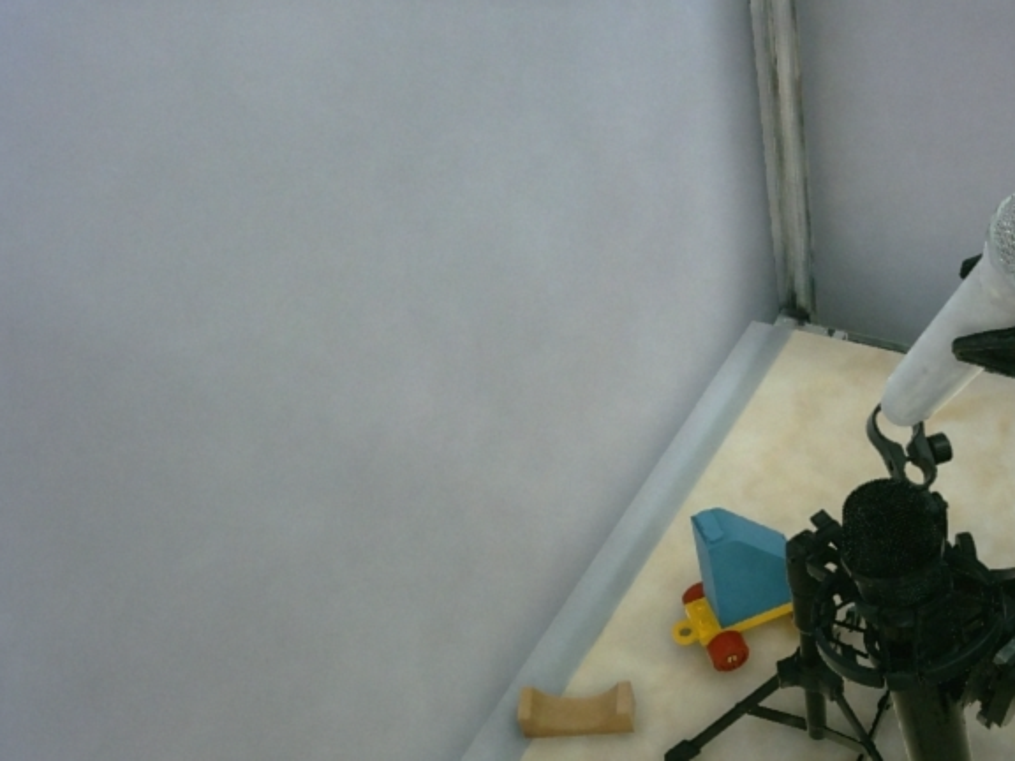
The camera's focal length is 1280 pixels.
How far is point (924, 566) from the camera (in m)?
0.609
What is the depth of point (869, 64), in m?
1.010
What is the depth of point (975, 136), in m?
1.009
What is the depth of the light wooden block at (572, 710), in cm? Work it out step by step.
Physical size: about 7.9 cm
Opposite edges: (518, 714), (635, 706)
Size in pixels = sqrt((635 - 518)^2 + (714 - 706)^2) = 117 px
Depth = focal length * physical size / size in pixels = 1280 * 7.9 / 117 = 86.4 cm
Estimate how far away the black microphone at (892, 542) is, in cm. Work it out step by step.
Physical size: about 6.3 cm
Opposite edges: (892, 477), (892, 607)
Size in pixels = 607 - 477 = 130 px
Depth = focal length * physical size / size in pixels = 1280 * 6.3 / 130 = 62.0 cm
